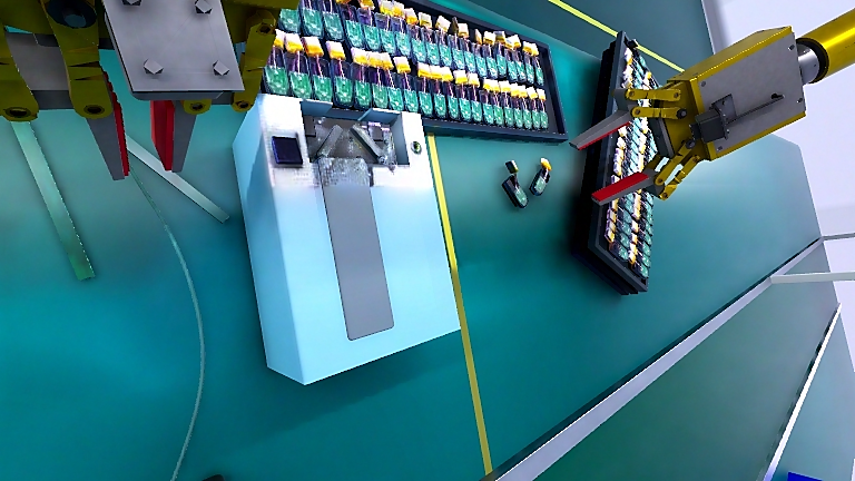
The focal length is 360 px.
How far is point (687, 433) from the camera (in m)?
0.715
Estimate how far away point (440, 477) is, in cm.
36.7
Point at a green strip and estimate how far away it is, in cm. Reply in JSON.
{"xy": [70, 239], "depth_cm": 23.0}
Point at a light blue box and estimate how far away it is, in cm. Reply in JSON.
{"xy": [366, 221], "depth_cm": 25.7}
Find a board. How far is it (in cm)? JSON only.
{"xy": [343, 72], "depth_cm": 34.8}
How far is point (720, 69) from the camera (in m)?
0.348
